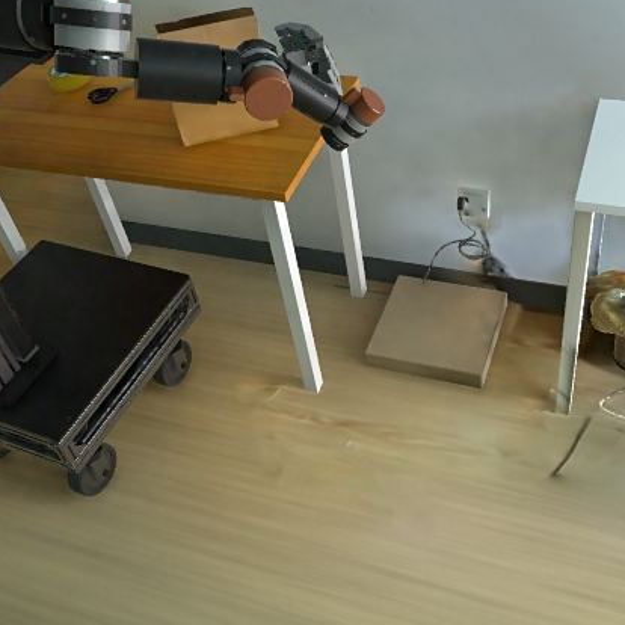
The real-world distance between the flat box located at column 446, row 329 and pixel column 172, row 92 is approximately one hundred eighteen centimetres.
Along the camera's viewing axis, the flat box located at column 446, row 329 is two hundred twenty-nine centimetres out.
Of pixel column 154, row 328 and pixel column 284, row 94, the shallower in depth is pixel column 284, row 94.
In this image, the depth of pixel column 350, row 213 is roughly two hundred twenty-eight centimetres.
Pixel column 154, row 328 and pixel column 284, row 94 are eighty-seven centimetres apart.
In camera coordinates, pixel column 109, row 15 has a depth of one hundred thirty-one centimetres.
